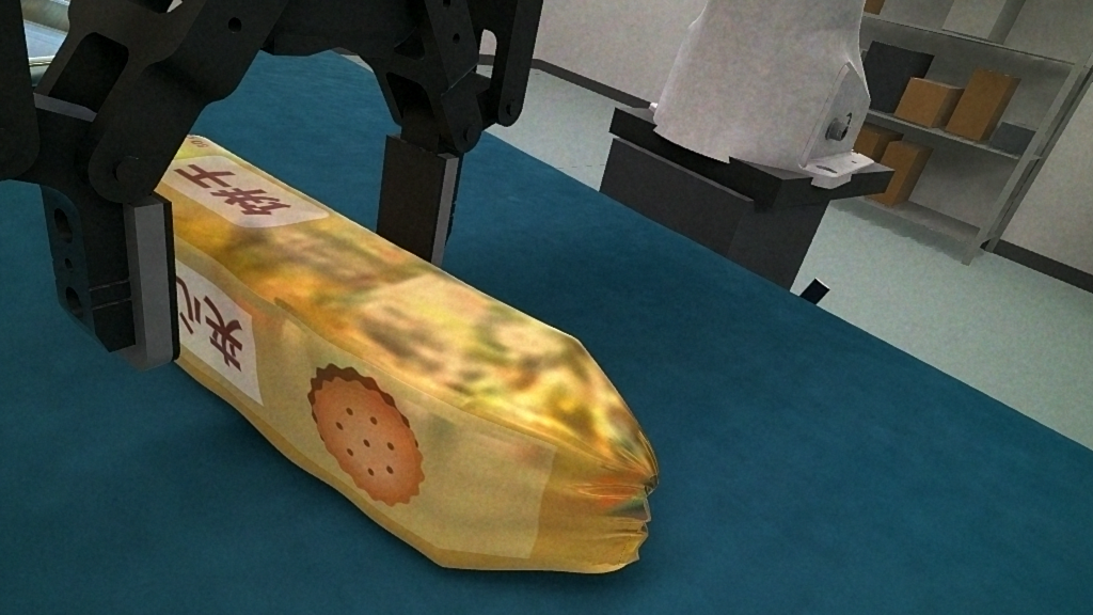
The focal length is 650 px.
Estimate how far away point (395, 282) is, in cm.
15.4
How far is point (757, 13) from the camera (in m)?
0.463
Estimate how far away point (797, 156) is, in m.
0.490
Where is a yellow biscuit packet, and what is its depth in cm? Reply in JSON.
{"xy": [389, 388], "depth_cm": 12.6}
